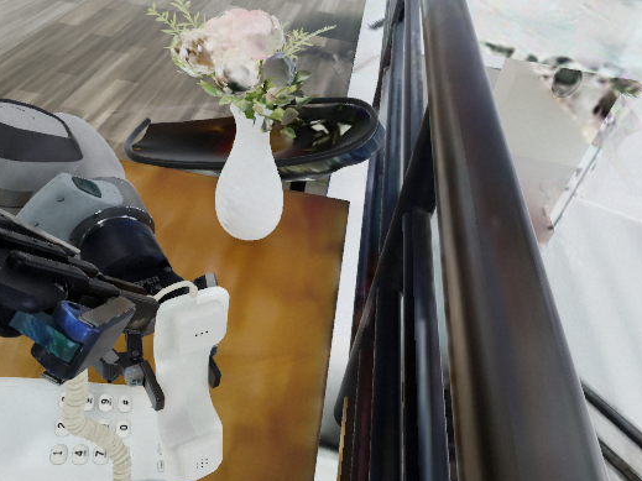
point x=40, y=173 depth value: 47 cm
the coiled handset cord at x=81, y=391 vs the flower bouquet at x=230, y=43 farther: the flower bouquet
depth at point x=5, y=186: 45 cm
the telephone handset at x=179, y=349 z-depth: 36 cm
the white vase at x=251, y=202 z distance from camera: 74 cm
point x=124, y=210 camera range: 49 cm
point x=31, y=304 distance from lens: 21 cm
